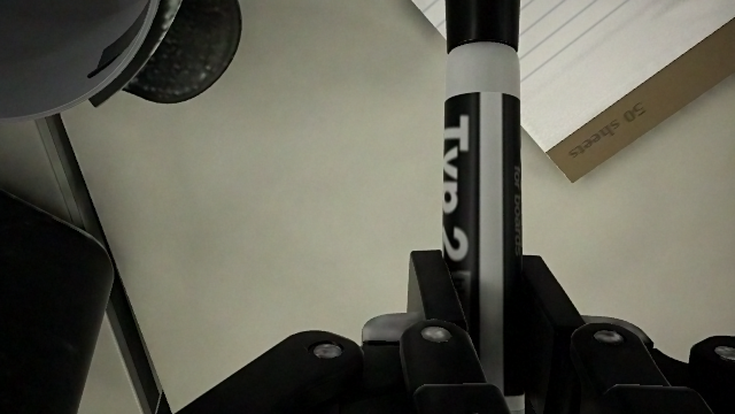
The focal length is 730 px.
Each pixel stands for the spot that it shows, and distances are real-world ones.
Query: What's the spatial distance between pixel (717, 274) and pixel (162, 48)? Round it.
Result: Estimated: 0.31 meters.
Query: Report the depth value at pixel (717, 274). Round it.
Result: Roughly 0.39 meters.
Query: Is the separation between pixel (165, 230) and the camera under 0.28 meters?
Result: No
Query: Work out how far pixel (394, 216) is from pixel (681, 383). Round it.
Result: Around 0.25 meters.
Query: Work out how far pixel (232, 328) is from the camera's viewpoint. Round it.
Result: Around 0.40 meters.
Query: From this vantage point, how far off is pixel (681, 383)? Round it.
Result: 0.12 meters, roughly.
